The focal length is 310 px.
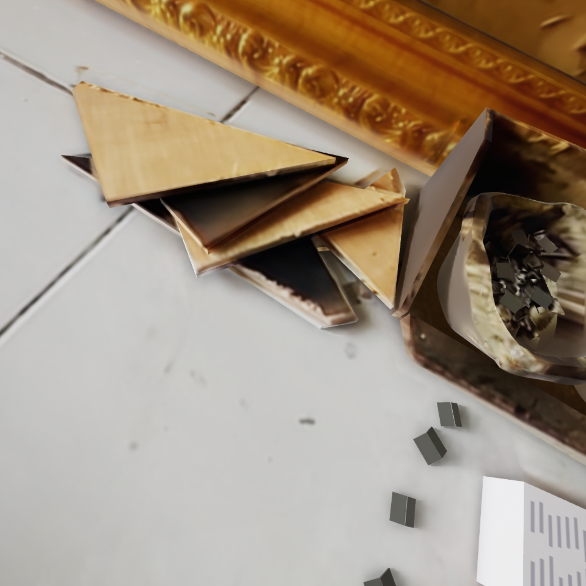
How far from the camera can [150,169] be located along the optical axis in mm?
162

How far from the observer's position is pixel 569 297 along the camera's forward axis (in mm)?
164

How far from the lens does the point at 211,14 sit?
19.0cm

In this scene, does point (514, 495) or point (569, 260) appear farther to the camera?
point (569, 260)

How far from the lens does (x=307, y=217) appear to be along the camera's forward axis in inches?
6.79

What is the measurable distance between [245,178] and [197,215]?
0.119ft

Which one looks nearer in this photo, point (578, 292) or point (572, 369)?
point (572, 369)

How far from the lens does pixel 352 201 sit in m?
0.184

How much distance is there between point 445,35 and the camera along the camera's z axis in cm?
17.8

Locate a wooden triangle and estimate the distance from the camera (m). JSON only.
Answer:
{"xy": [374, 241], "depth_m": 0.180}

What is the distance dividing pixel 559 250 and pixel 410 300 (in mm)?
95

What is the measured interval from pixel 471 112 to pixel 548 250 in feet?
0.297

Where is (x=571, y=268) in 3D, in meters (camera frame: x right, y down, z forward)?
(0.151, -0.013, 0.169)

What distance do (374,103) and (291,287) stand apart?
126 millimetres

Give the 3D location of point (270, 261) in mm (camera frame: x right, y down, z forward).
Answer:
(-12, -17, 165)

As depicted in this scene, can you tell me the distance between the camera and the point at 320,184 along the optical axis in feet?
0.614

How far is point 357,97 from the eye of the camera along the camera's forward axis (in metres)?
0.189

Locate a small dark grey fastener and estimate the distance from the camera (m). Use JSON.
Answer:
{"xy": [425, 447], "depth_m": 0.142}

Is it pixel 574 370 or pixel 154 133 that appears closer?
pixel 574 370
